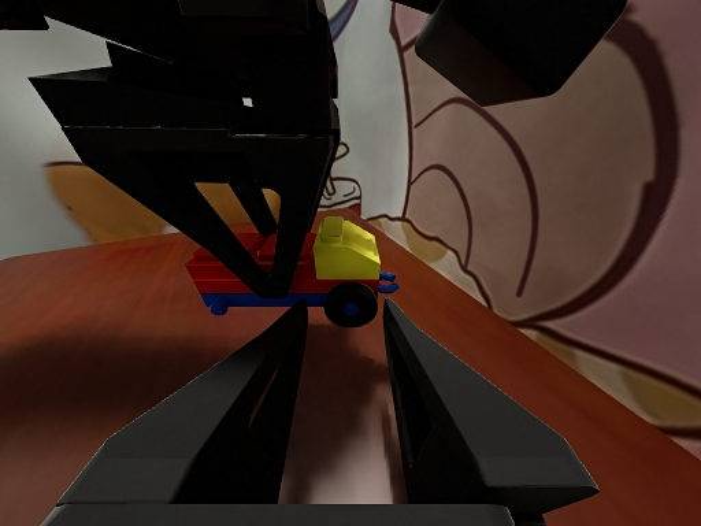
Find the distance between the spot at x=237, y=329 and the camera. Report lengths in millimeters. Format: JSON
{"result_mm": 214}

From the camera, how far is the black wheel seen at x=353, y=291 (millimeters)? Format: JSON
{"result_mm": 99}

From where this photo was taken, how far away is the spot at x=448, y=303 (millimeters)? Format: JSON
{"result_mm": 246}

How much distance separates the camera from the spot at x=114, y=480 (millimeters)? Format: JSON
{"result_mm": 33}

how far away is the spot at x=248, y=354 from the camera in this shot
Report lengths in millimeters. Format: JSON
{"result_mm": 62}

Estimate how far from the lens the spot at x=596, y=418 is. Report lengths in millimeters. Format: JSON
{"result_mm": 149}

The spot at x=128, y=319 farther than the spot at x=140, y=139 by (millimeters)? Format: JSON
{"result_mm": 174}

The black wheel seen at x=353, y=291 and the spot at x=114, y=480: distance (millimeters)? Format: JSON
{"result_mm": 80}

